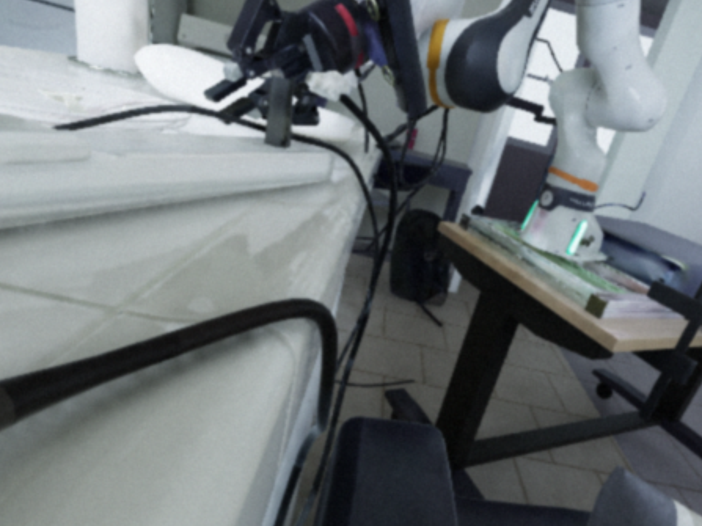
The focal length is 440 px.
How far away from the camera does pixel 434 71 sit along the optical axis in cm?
51.6

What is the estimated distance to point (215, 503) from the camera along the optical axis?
0.083m

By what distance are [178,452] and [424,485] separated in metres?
0.496

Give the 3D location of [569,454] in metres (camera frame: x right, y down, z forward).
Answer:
(0.790, 0.692, 1.474)

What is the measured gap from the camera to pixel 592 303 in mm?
780

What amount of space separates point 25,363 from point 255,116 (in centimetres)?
38.5

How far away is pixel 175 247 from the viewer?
0.187 meters

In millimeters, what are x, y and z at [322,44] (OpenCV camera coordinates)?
(-25, -219, 459)

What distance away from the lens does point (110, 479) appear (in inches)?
3.17

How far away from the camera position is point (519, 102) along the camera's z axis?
142.9 cm

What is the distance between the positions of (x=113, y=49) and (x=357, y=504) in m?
0.747

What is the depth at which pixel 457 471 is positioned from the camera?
3.783 ft

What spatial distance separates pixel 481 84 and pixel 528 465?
4.421ft

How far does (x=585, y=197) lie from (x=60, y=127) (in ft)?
3.019

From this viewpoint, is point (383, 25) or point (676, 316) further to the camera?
point (676, 316)

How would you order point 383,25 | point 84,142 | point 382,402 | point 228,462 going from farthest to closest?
point 382,402, point 383,25, point 84,142, point 228,462

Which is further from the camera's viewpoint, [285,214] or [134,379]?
[285,214]

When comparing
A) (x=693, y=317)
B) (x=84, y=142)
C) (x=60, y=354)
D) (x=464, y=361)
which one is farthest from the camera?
(x=464, y=361)

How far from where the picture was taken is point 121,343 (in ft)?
0.405

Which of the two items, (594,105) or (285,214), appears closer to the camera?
(285,214)

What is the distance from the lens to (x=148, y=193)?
21.7 centimetres

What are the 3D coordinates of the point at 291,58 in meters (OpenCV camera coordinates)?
(-0.054, -0.197, 0.446)

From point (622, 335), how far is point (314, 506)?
2.861 feet
